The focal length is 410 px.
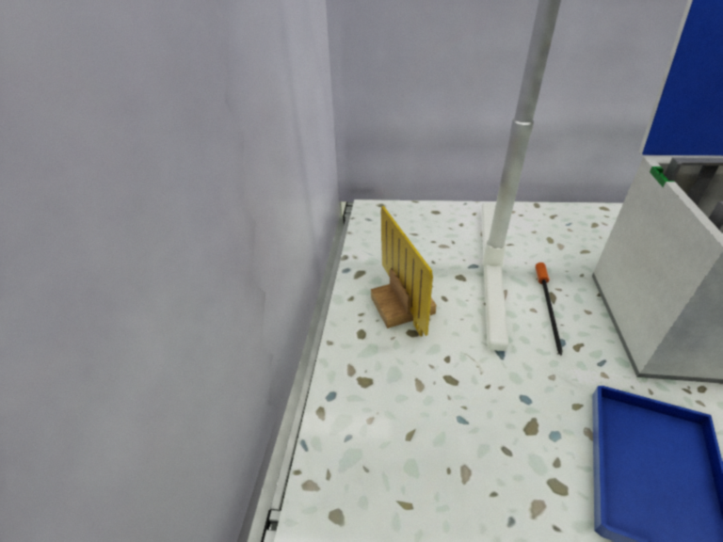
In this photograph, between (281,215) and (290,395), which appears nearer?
(281,215)

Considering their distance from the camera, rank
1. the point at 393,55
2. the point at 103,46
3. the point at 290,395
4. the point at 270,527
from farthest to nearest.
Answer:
the point at 393,55 > the point at 290,395 > the point at 270,527 > the point at 103,46

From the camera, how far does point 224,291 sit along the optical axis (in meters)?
0.362

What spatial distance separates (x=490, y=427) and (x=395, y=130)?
0.568m

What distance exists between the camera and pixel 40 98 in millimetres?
175

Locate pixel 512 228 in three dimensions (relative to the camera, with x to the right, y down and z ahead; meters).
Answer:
(0.291, -0.082, 0.779)

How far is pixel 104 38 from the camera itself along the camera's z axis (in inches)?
8.23

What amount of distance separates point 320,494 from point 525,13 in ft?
2.478

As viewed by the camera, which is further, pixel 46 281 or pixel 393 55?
pixel 393 55

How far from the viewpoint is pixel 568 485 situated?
0.429 meters

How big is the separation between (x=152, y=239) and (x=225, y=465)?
0.240m

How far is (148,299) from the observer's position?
0.256m

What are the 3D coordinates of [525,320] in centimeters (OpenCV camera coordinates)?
(24.5, 7.4, 60.3)

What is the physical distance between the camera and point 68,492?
0.661 ft

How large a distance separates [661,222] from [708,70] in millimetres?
184

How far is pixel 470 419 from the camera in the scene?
0.490 metres

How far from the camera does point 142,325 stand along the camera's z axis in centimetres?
25.2
